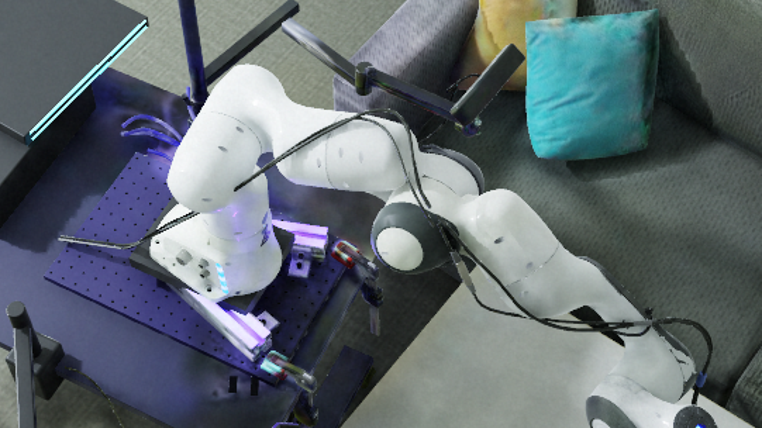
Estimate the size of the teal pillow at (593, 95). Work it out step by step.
True size ≈ 29.4 cm
Endpoints: (592, 15), (594, 157)
Apparent size = √((594 - 592)² + (157 - 15)²) = 142 px
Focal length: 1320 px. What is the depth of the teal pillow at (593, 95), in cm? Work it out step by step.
Distance from the camera = focal length · true size / apparent size = 1320 · 29.4 / 142 = 273.3 cm
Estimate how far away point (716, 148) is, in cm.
282.6
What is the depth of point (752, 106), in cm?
273.9
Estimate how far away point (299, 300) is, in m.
2.249
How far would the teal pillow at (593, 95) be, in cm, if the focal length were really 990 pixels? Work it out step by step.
Distance from the camera = focal length · true size / apparent size = 990 · 29.4 / 142 = 205.0 cm
